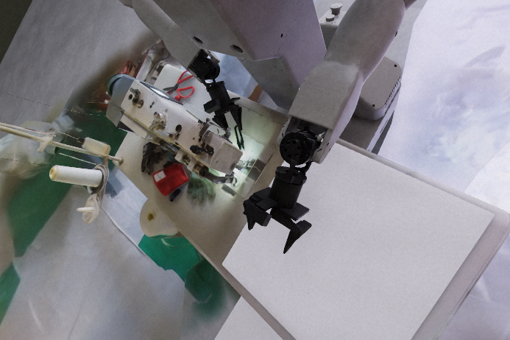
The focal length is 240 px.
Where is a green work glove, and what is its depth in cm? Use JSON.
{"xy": [199, 182], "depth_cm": 82.3}
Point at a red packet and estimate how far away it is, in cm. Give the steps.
Position in the image: (171, 182)
Edges: (156, 186), (186, 172)
Span in the image = √((186 - 156)² + (186 - 172)²) = 33 px
Physical span ≈ 12.9 cm
Depth = focal length · physical span / span in the image = 240 · 12.9 / 33 = 93.8 cm
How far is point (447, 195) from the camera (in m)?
0.510
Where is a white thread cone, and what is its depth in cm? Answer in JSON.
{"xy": [93, 176], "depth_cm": 94.7}
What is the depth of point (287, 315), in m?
0.606
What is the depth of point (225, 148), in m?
0.579
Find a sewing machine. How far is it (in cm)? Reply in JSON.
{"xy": [176, 127], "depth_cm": 64.7}
